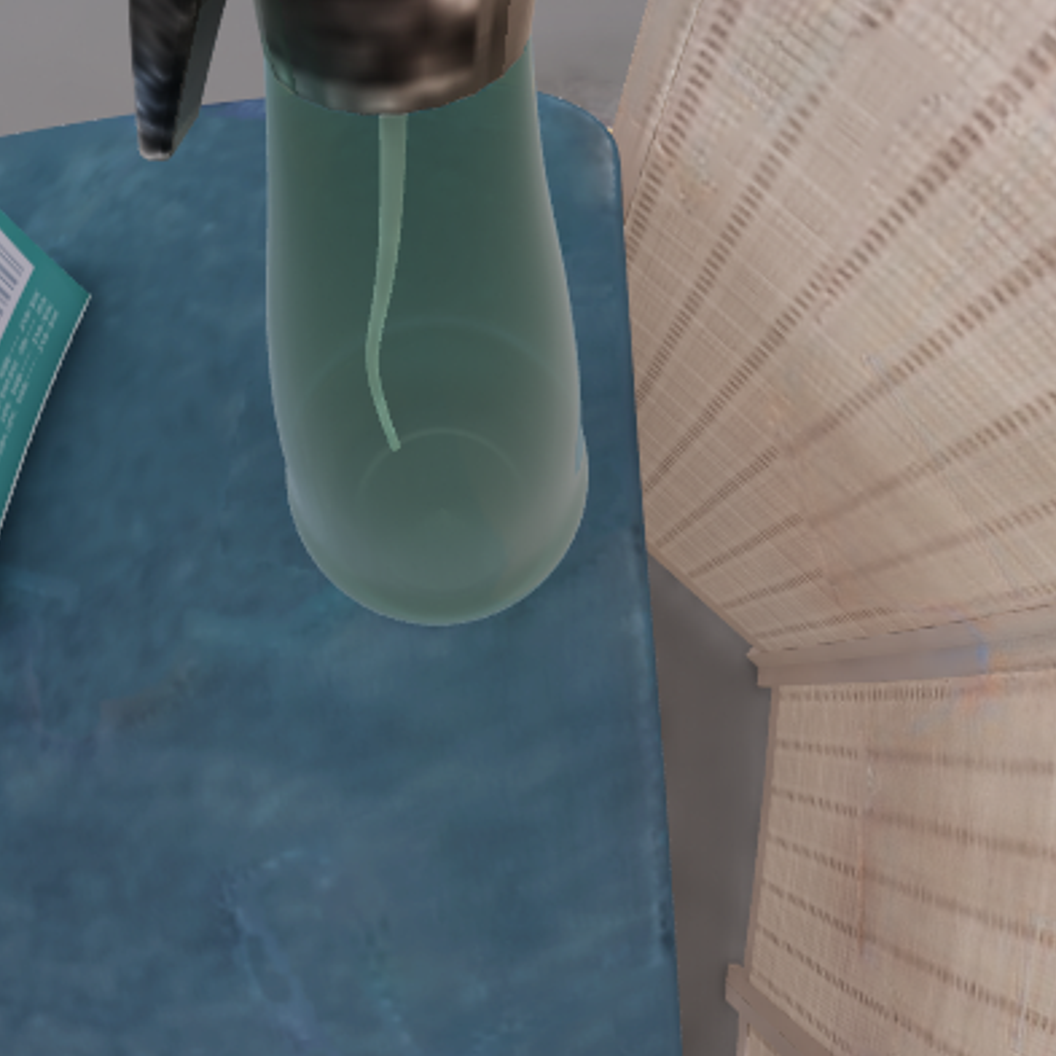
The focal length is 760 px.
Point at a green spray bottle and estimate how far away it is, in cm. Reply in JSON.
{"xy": [364, 235], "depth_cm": 8.3}
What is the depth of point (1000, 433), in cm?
41.1
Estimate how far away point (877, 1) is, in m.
0.265
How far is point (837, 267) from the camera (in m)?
0.410
